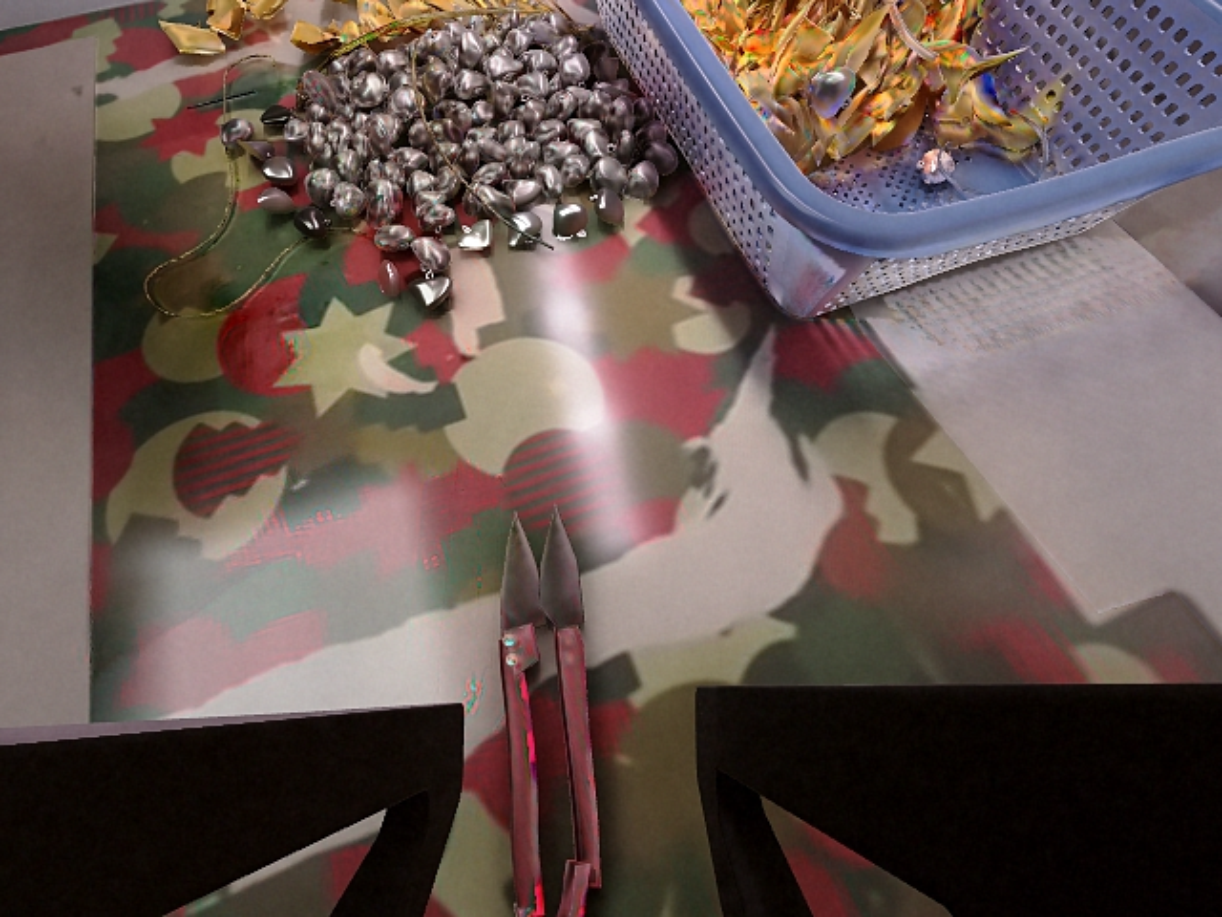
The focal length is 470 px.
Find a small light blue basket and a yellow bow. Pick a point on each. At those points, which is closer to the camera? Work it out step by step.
Small light blue basket: pixel (923, 241), depth ≈ 12.0 cm
Yellow bow: pixel (199, 41), depth ≈ 24.4 cm
Depths: 12.0 < 24.4
Answer: small light blue basket
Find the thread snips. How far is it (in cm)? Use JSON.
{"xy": [520, 579], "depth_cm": 14.7}
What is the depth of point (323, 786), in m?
0.042
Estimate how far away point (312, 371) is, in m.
0.179
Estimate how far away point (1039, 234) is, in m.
0.188
